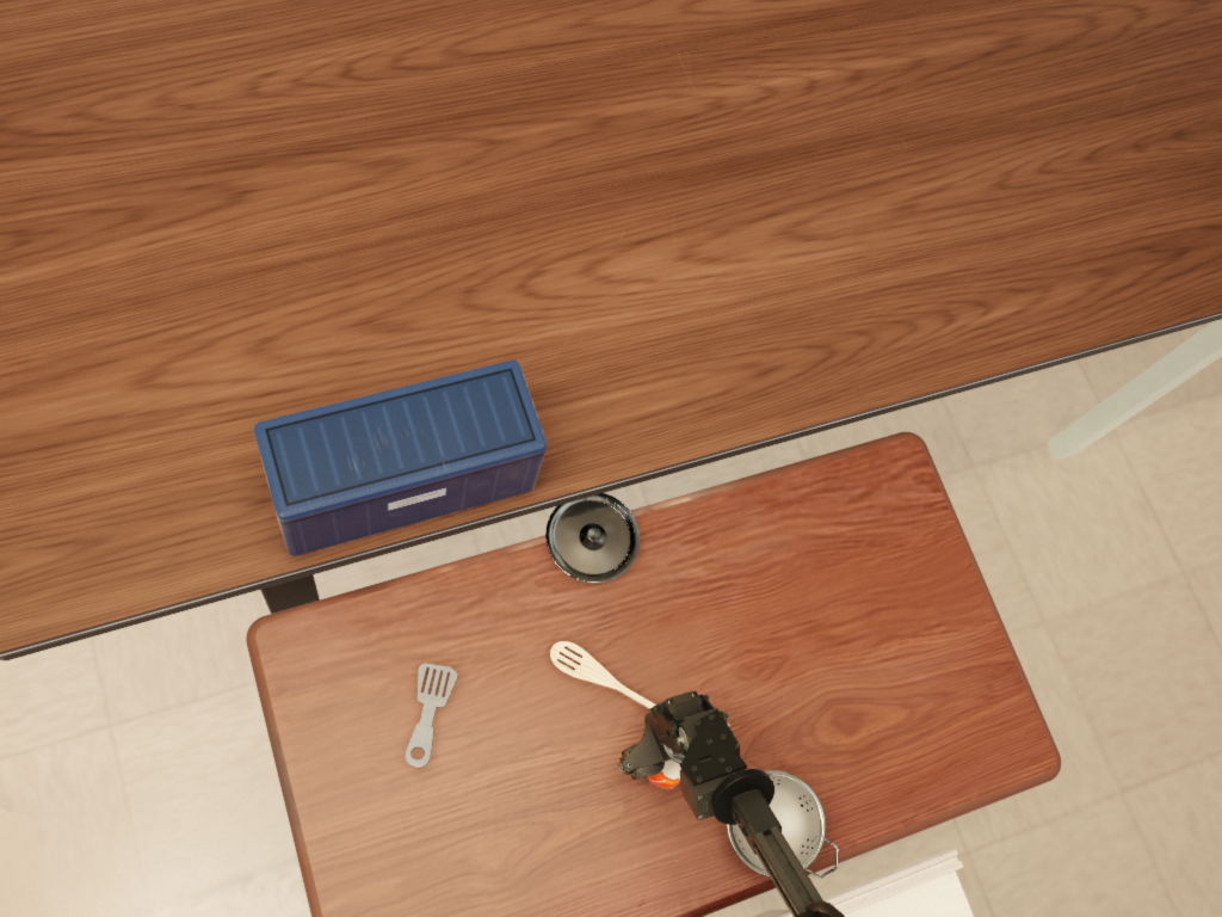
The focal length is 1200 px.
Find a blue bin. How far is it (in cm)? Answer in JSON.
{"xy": [389, 472], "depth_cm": 100.8}
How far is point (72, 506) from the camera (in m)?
1.072
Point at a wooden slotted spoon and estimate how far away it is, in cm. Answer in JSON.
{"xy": [597, 677], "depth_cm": 118.6}
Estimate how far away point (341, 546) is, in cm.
109.9
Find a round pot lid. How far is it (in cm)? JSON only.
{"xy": [590, 527], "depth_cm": 124.3}
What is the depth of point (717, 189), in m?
1.303
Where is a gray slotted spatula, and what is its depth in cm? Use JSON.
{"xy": [434, 701], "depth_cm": 115.5}
